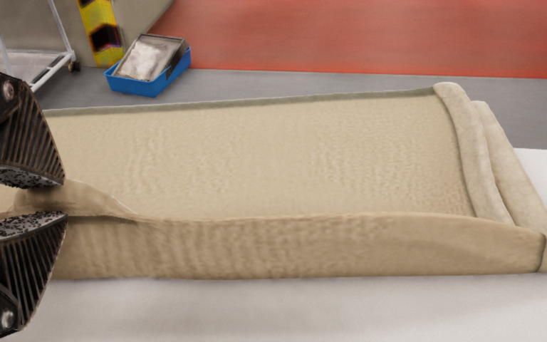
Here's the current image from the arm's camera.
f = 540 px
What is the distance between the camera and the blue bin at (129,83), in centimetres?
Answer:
194 centimetres
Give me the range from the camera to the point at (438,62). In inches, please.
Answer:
79 inches
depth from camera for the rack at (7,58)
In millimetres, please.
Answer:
1738 millimetres
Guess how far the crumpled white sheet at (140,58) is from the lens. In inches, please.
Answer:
78 inches
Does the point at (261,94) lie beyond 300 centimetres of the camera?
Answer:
No
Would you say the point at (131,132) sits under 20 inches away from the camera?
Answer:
Yes
